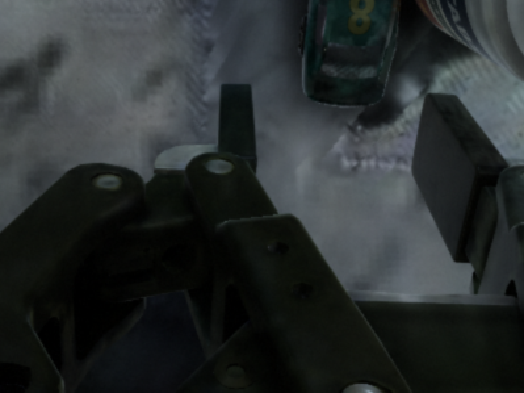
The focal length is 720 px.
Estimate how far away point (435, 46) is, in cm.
21.6
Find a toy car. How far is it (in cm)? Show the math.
Pixel: (351, 25)
Edges: (308, 4), (399, 16)
Size in pixels = √((399 − 308)² + (16 − 4)²) = 92 px
Real size ≈ 2.5 cm
Distance from the camera = focal length × real size / size in pixels = 720 × 2.5 / 92 = 19.6 cm
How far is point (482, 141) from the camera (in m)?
0.143
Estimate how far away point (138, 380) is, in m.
0.173
